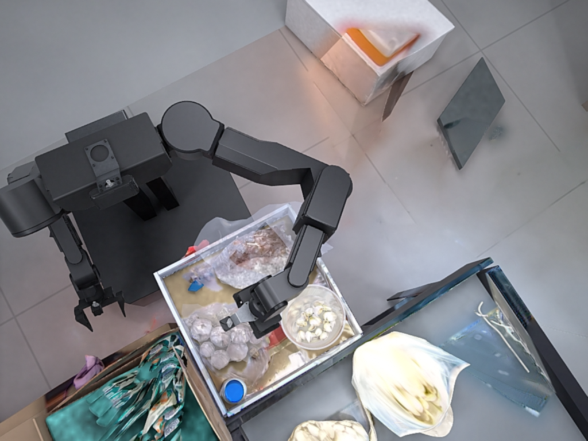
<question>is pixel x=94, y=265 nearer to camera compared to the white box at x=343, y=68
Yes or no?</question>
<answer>yes</answer>
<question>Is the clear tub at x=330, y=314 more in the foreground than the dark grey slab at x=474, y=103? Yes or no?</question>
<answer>yes</answer>
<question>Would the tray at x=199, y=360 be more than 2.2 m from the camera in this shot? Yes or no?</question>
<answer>no</answer>
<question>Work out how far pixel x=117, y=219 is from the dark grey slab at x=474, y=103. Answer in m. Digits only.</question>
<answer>1.67</answer>
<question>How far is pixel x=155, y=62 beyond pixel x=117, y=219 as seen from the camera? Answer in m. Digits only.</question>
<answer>0.45</answer>
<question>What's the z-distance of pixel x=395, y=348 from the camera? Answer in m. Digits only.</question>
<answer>1.13</answer>
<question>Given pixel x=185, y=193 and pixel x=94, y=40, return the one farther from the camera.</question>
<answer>pixel x=94, y=40</answer>
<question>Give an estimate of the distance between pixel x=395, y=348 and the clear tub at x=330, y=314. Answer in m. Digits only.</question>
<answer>0.18</answer>
